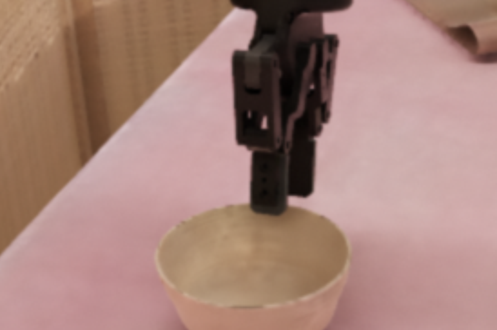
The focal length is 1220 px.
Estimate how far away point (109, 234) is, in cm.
87.0
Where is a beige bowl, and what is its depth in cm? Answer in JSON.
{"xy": [240, 291], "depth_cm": 77.2}
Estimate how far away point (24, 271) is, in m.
0.844
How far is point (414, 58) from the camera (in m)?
1.077
